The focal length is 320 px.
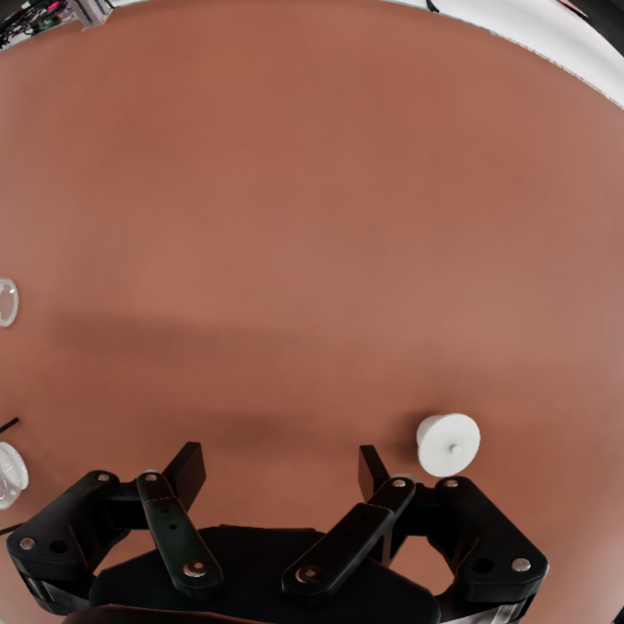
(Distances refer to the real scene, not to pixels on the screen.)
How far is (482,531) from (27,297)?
378 millimetres

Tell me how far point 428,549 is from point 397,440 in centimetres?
14.0

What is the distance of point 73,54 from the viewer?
0.236m

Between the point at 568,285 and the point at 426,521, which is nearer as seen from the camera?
the point at 426,521

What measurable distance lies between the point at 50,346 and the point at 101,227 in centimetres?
12.4

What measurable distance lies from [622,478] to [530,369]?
0.305 m

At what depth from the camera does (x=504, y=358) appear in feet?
0.821

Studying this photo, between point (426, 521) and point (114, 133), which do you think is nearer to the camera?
point (426, 521)

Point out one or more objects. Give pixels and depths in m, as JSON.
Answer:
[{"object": "white crucible lid", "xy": [444, 443], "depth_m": 0.204}]

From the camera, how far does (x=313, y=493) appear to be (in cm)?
24.0

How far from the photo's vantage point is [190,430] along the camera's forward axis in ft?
0.776

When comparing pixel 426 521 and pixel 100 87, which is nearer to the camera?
pixel 426 521

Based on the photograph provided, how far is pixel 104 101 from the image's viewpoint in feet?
0.779

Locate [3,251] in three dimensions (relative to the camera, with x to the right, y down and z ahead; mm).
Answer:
(-339, -61, 229)

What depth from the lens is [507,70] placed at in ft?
0.854

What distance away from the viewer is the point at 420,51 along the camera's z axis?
0.835ft

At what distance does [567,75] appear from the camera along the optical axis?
268 millimetres

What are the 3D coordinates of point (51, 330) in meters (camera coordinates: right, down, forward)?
(-0.246, 0.021, 0.232)
